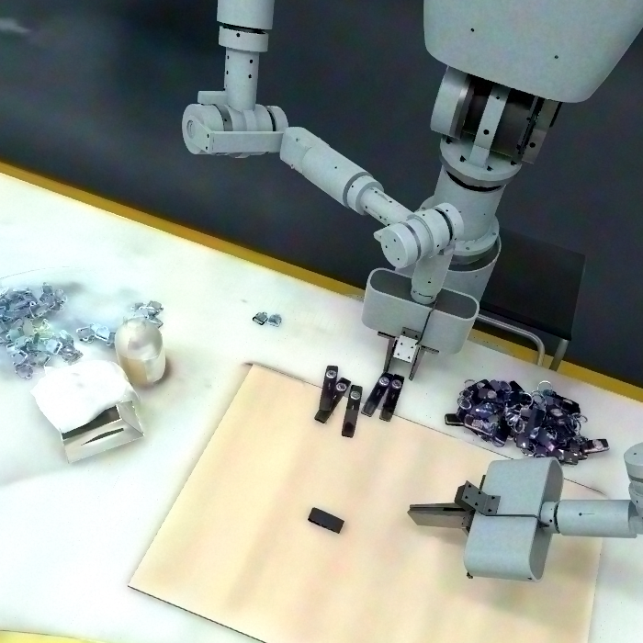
<question>Say the depth of the small open box seen at [97, 423]. In cm, please. No need to be exact.</question>
<answer>roughly 99 centimetres</answer>
<question>Measure the surface at [240, 441] to the surface at [540, 39], straight line. In cm, please. No need to be exact.</question>
<answer>roughly 64 centimetres</answer>
<question>Is the camera closer to the surface at [140, 187] than to the surface at [540, 39]? Return a boolean.</question>
<answer>false</answer>
<question>Kindly provide the distance between the surface at [86, 478] and the surface at [124, 346]. In cm, please. No need to be exact.</question>
<answer>roughly 19 centimetres</answer>
<question>what is distance of the surface at [86, 478] to the camera
In cm, please. No need to be exact.</question>
<answer>roughly 100 centimetres</answer>
<question>How far is the surface at [124, 346] from where the picture was taken in cm? No need to be exact.</question>
<answer>roughly 103 centimetres</answer>
